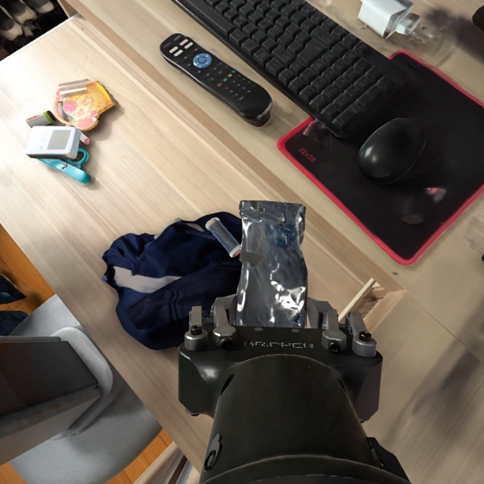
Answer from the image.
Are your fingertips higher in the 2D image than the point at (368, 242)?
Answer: No.
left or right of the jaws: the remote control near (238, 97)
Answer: Easy: left.
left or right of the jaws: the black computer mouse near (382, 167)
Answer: Easy: right.
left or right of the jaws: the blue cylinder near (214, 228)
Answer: Easy: left.
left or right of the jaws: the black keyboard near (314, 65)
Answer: Easy: right.
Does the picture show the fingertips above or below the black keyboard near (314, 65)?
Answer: In the picture, the fingertips are below the black keyboard near (314, 65).
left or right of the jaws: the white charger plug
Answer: Easy: right.
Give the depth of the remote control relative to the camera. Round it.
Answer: It's 0.31 metres away.
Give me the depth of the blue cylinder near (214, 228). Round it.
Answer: About 0.33 metres.
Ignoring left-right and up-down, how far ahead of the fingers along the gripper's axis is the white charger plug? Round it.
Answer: The white charger plug: 0.15 metres.
